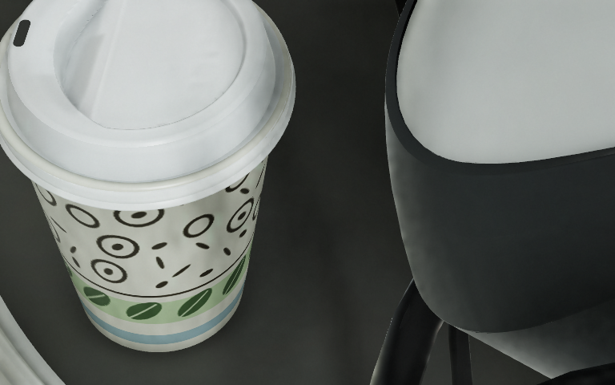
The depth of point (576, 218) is 19.0 cm.
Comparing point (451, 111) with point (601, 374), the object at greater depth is point (451, 111).
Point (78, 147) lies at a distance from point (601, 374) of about 25.2 cm.
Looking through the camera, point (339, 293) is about 51.1 cm away.
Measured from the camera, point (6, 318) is 50.2 cm away.
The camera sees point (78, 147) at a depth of 39.3 cm.
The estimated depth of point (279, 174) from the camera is 54.3 cm.
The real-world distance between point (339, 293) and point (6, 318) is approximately 11.9 cm.
